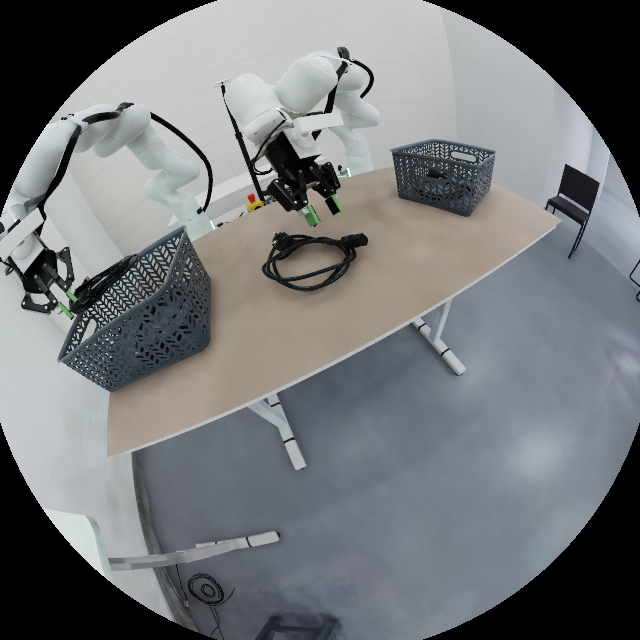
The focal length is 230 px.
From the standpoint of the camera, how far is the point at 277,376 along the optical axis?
10.91 inches

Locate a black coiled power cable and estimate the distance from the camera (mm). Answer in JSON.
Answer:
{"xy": [281, 245], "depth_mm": 414}

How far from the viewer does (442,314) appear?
3.249 feet

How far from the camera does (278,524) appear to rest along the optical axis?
77.3 centimetres

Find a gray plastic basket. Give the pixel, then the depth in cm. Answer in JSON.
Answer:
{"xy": [117, 367], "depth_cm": 27.8}

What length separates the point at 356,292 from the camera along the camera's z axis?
0.338 meters

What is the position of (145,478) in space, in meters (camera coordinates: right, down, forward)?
(-1.155, 1.049, 0.962)

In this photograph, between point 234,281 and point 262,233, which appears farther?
point 262,233

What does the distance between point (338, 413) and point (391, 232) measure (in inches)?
36.67

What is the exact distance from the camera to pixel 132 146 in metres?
0.423

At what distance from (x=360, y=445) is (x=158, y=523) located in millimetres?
1356

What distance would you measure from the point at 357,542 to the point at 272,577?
0.462 m

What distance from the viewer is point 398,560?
1.851ft

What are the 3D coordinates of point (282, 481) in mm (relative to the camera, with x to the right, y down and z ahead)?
(-181, 778, 917)

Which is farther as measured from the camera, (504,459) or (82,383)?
(82,383)

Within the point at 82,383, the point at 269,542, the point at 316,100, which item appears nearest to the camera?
the point at 316,100

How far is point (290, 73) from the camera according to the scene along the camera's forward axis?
0.240m

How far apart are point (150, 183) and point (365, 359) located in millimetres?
1338

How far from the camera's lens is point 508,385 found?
0.932m
